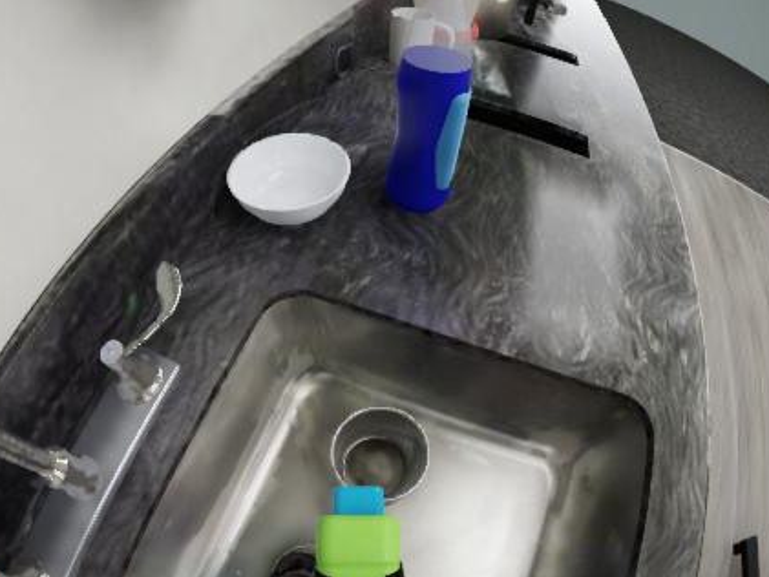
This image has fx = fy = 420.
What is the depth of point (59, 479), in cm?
22.0
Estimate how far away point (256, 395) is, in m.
0.413
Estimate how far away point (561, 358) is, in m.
0.353
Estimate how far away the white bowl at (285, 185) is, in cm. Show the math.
Physical size ≈ 12.8 cm
Edges: (226, 178), (348, 178)
Size in the image = 348 - 226 = 122 px
Distance = focal length · physical size / size in the image = 420 · 12.8 / 122 = 44.1 cm
